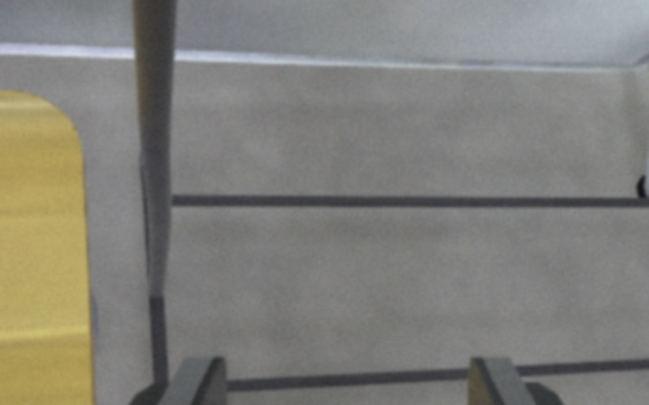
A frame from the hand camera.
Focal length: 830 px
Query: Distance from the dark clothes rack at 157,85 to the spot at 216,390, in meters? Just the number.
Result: 0.304
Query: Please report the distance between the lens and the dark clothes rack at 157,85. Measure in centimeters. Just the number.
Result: 42.6
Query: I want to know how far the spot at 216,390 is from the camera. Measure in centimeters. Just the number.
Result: 14.3
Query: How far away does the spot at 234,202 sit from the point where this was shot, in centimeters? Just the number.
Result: 109.1
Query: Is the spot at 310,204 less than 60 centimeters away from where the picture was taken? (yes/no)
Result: No.
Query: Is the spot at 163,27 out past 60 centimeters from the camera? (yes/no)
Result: No.
